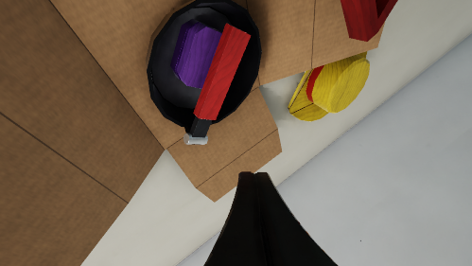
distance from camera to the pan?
The pan sits about 21.1 cm away.

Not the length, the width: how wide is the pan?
Something like 9.9 cm.

